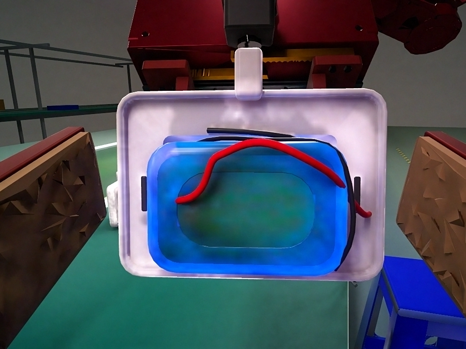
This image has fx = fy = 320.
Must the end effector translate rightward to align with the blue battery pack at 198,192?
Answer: no
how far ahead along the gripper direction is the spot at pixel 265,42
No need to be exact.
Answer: 11 centimeters
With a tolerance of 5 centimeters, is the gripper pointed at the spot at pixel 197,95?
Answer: yes
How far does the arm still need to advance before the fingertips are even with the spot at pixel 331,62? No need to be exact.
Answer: 11 centimeters
